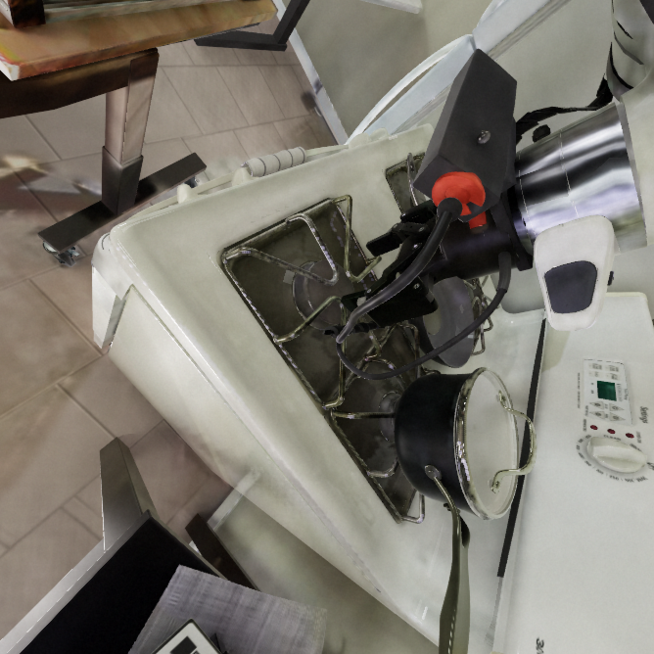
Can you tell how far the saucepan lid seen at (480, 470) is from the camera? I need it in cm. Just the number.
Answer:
29.0
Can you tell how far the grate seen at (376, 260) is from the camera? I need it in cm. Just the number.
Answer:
39.0
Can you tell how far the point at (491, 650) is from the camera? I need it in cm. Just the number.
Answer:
30.1
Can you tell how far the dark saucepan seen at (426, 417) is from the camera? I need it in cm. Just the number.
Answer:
31.7
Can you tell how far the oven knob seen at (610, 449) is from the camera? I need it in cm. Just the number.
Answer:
37.9
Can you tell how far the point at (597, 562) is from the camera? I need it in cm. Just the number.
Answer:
31.0
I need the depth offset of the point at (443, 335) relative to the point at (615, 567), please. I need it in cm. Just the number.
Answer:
25.5
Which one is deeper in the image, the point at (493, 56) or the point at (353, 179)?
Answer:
point at (493, 56)
